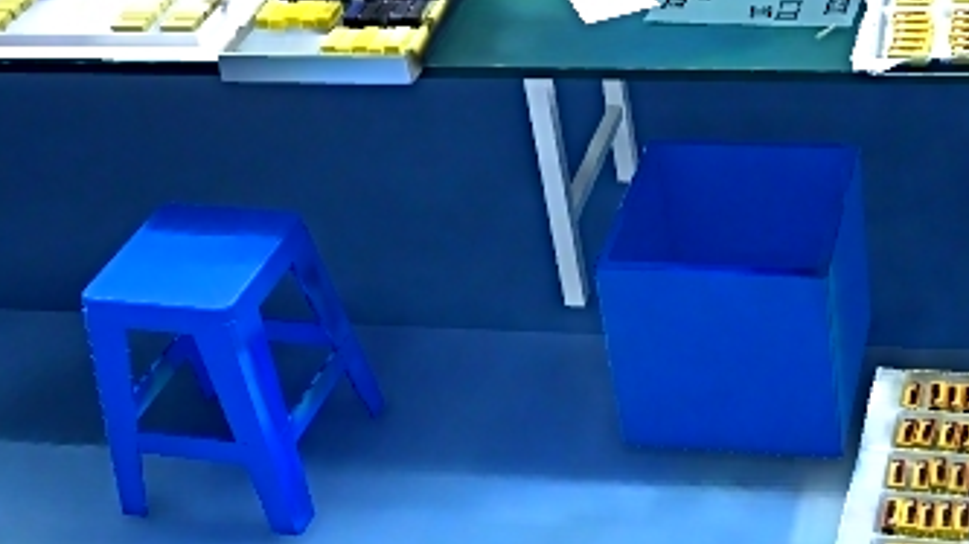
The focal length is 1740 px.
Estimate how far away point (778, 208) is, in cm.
326.2
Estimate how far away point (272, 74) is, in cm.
280.6
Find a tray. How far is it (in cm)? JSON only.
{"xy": [120, 1], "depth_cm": 310.1}
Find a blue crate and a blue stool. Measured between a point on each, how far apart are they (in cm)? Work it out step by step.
Blue crate: pixel (778, 306), depth: about 289.3 cm
Blue stool: pixel (202, 301), depth: about 284.7 cm
Gap across the image: about 94.5 cm
Depth gap = 289.3 - 284.7 = 4.6 cm
Straight-line distance = sqrt(gap across the image^2 + depth gap^2) = sqrt(94.5^2 + 4.6^2) = 94.6 cm
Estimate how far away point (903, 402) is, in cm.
280.0
